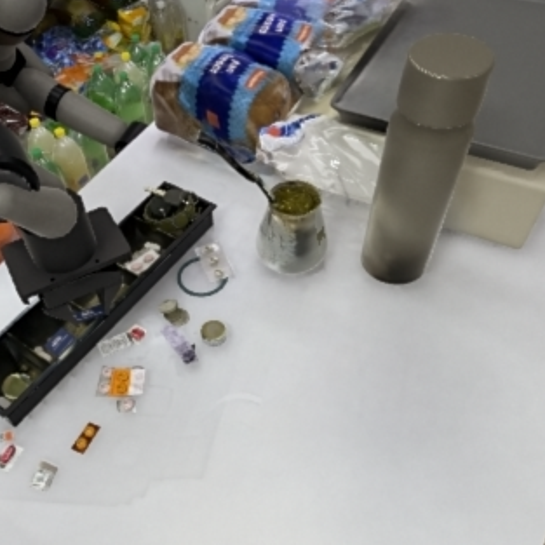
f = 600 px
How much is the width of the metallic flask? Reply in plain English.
For the metallic flask, the width is 0.072 m.

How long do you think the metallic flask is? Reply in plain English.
The longest side of the metallic flask is approximately 0.253 m.

